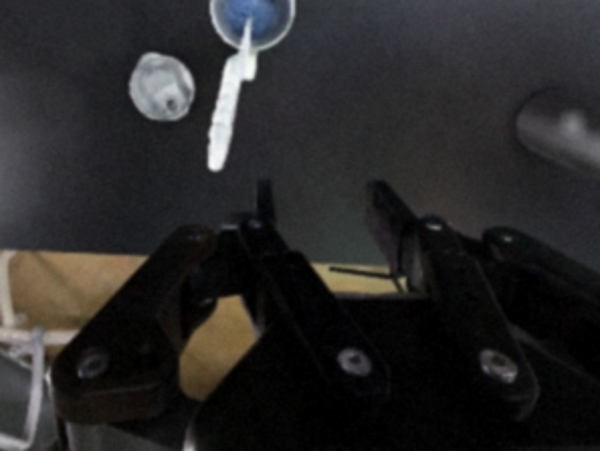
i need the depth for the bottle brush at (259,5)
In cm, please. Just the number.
35.9
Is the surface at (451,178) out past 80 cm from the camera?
No
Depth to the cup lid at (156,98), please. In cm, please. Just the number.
47.3
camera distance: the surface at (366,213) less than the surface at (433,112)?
Yes
